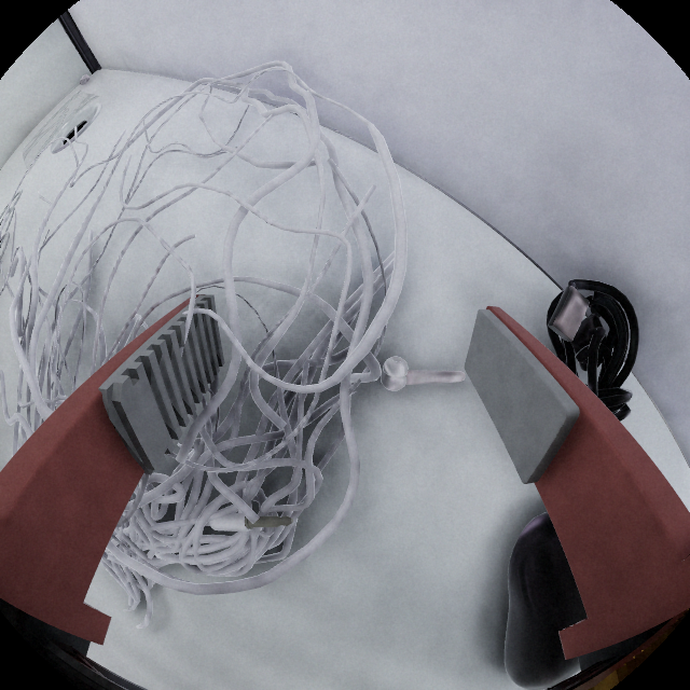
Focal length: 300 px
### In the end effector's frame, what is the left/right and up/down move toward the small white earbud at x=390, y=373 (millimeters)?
right 14 mm; down 17 mm

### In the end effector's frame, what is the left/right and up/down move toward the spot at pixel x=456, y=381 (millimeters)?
right 37 mm; down 23 mm

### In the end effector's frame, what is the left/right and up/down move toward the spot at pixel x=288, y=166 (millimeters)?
left 18 mm; up 44 mm

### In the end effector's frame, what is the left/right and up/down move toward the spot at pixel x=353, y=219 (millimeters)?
right 2 mm; up 27 mm

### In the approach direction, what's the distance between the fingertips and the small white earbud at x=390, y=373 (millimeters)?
7 mm

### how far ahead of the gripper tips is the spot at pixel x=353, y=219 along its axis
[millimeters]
8 mm

